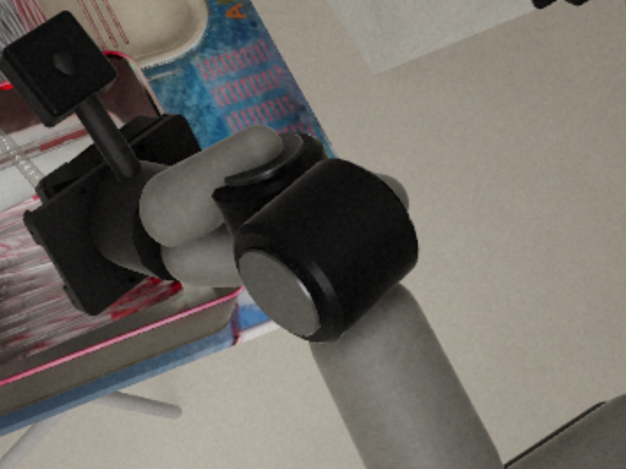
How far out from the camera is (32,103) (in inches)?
25.14

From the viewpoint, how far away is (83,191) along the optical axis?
0.67 m

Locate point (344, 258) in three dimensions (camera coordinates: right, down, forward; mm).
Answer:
(13, 10, 535)

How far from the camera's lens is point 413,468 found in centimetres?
58.5

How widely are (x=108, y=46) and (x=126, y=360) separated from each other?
22.9 centimetres

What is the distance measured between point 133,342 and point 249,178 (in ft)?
0.67

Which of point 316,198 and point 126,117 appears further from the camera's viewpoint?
point 126,117

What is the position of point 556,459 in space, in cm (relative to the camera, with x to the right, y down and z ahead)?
(21.2, 19.6, 111.9)

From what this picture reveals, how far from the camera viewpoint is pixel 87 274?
0.67m

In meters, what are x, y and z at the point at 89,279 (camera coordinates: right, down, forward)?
(-0.116, 0.023, 0.674)

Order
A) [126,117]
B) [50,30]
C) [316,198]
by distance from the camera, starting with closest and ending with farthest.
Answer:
[316,198]
[50,30]
[126,117]

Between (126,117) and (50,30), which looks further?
(126,117)

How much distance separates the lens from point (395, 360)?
565mm

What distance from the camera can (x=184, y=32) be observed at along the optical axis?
0.90m

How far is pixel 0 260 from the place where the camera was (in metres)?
0.79

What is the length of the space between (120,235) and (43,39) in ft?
0.33

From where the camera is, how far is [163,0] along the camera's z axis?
91.2 centimetres

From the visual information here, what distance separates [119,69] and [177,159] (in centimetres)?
15.9

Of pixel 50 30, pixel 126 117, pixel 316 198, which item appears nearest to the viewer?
pixel 316 198

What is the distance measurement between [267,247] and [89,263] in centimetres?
16.2

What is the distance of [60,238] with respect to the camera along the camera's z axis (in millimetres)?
661

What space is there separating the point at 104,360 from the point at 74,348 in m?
0.04
